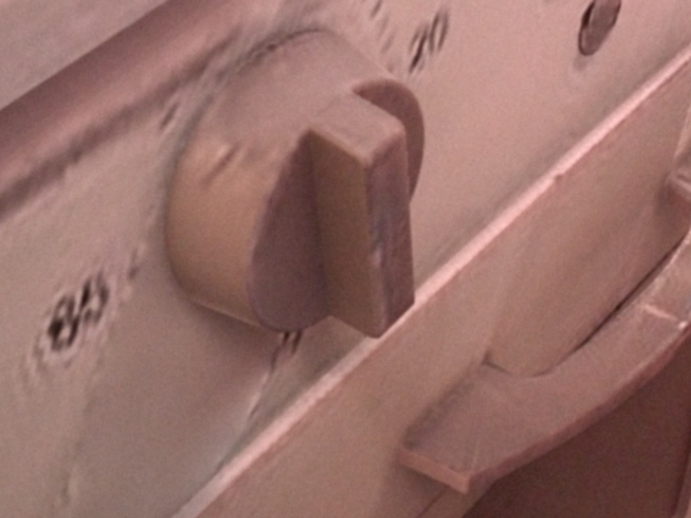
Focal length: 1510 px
- the oven knob seen at column 256, row 246 to the spot at column 317, row 124 dist: 2 centimeters
- lens-to-oven knob seen at column 256, row 246 distance: 20 centimeters
- the spot at column 315, row 478 distance from the spot at column 491, row 406: 5 centimeters
- depth of the spot at column 287, row 433: 25 centimeters
- the spot at column 662, row 471 distance from lens: 48 centimeters
- the spot at column 356, row 114 → the spot at column 560, row 406 length: 12 centimeters
- distance camera to the spot at column 491, row 406: 30 centimeters
- the spot at column 560, row 406 distance from lens: 29 centimeters
